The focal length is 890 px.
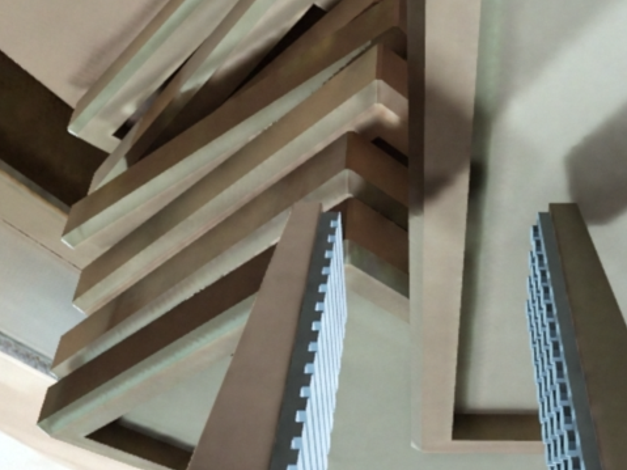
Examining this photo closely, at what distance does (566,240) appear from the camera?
13.5 cm

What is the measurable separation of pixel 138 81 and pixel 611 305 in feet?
0.644

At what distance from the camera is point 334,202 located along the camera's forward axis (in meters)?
0.200

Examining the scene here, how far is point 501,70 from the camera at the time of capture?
5.23 inches

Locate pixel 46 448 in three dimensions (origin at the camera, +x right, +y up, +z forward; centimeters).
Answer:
(-15.1, -12.2, 54.6)

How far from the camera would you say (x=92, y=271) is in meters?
0.275

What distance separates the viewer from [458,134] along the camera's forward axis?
13.5 cm

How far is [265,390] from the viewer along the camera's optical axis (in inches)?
4.47

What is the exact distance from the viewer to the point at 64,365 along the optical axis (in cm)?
27.3

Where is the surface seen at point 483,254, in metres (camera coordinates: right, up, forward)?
(0.033, -0.004, 0.170)

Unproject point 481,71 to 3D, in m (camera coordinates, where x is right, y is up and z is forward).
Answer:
(0.026, 0.025, 0.134)

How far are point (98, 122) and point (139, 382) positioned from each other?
3.85 inches

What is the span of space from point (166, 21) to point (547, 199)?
0.150 meters

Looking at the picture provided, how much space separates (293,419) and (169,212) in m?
0.147

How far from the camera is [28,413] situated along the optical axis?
1.675ft

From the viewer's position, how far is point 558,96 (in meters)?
0.136

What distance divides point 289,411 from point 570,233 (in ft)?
0.178
